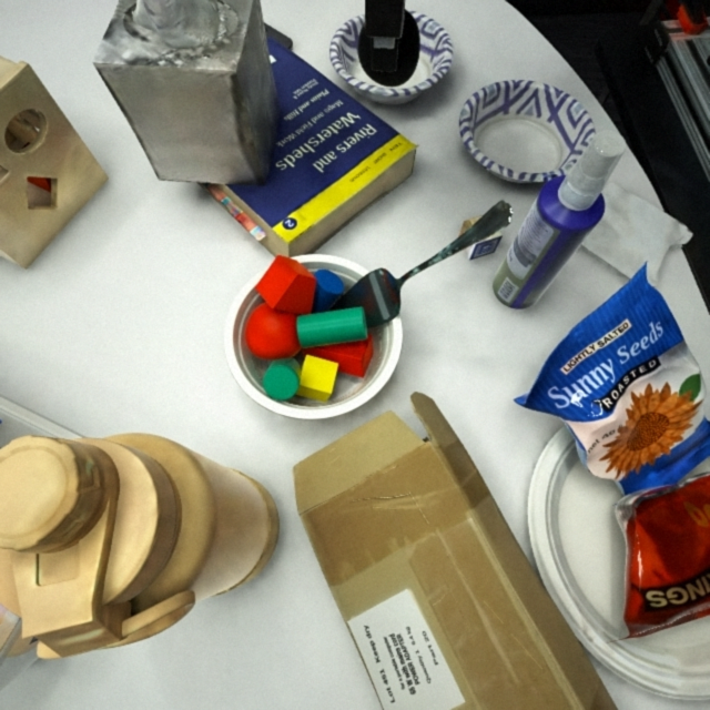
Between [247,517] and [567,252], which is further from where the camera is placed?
[567,252]

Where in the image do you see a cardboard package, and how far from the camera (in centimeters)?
(439, 578), 32.4 centimeters

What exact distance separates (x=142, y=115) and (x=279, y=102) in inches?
6.30

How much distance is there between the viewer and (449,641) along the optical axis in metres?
0.313

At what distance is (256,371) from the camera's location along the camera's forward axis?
1.384 feet

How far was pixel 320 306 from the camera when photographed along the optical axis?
422mm

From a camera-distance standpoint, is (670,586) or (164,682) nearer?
(670,586)

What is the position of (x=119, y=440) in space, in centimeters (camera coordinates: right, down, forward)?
(-11.5, 4.2, 22.5)

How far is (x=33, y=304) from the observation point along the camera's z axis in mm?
479

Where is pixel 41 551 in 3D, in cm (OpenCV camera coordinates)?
(-11.2, 7.0, 16.4)

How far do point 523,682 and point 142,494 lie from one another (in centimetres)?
27.4

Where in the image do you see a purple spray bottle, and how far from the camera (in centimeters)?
[550,242], 36.7 centimeters

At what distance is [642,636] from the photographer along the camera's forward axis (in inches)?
13.74

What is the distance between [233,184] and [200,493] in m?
0.356

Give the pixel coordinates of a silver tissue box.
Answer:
(224,130)

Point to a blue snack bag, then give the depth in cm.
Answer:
(628, 433), 37.0 cm

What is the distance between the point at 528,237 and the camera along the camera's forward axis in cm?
38.4

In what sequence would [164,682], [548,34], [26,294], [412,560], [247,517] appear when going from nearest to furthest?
[247,517]
[412,560]
[164,682]
[26,294]
[548,34]

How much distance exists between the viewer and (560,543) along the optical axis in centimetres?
39.0

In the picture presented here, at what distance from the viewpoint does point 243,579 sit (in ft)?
1.116

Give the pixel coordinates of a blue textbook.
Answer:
(325, 155)

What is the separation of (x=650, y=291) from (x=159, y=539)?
365 mm
